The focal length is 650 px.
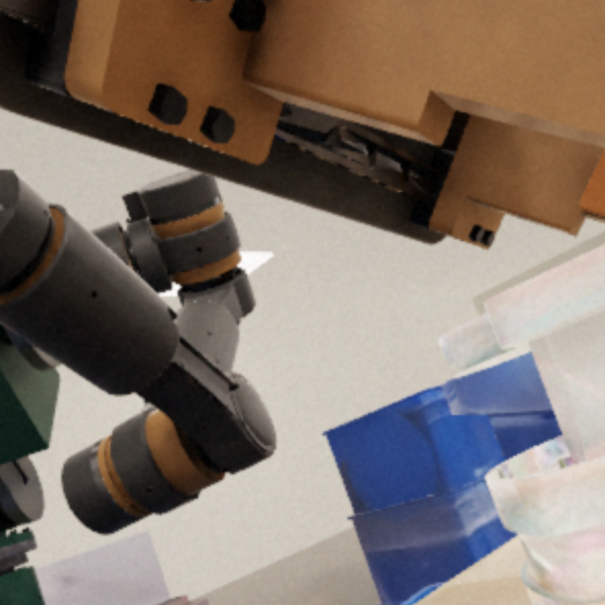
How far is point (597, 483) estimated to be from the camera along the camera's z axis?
7.0 centimetres

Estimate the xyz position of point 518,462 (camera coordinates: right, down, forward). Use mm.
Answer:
(37, 28, 109)

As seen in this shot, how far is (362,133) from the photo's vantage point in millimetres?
124

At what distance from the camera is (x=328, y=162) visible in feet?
0.419

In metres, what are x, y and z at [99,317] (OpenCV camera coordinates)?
(-0.097, 0.009, 0.314)

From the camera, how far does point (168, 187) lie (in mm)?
708

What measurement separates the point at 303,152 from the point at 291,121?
1.4 cm

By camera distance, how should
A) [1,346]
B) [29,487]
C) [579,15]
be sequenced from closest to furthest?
[579,15], [1,346], [29,487]

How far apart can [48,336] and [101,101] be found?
0.857ft

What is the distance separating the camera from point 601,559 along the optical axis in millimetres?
70

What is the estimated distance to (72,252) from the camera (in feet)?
0.984

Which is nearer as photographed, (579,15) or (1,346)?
(579,15)

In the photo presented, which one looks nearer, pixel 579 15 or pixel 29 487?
pixel 579 15

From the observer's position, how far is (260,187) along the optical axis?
115mm

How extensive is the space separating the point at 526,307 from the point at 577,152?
67mm

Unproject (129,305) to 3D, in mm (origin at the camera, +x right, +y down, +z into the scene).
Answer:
(-86, 4, 328)

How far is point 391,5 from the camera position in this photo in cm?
7.4

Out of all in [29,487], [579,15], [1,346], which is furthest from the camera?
[29,487]

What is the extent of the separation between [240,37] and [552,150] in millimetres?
81

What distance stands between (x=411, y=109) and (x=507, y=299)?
0.086ft

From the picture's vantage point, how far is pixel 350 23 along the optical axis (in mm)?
76
